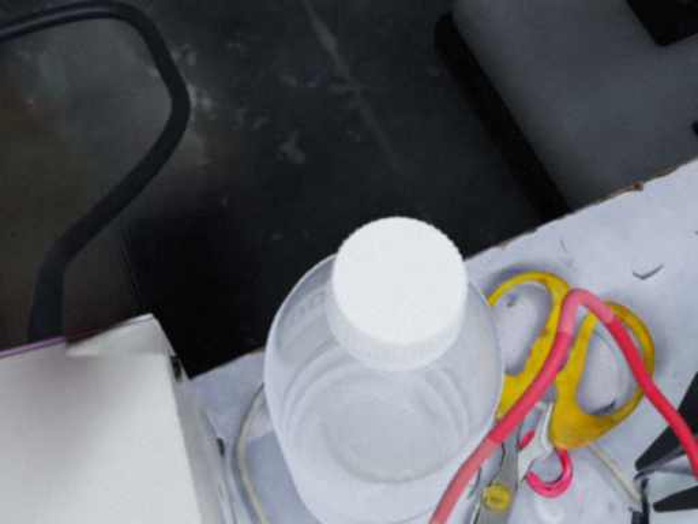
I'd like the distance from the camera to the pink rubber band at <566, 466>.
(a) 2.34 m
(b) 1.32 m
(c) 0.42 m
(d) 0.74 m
c
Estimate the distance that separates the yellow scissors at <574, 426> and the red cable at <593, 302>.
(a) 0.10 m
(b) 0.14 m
b
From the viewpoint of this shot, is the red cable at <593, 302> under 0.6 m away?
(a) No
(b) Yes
b
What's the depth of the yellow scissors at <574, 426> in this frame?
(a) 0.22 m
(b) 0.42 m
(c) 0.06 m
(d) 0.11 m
b
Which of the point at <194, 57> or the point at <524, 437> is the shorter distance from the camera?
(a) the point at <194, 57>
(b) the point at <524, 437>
b
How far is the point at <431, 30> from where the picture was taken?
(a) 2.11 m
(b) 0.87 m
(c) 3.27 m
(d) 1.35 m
d
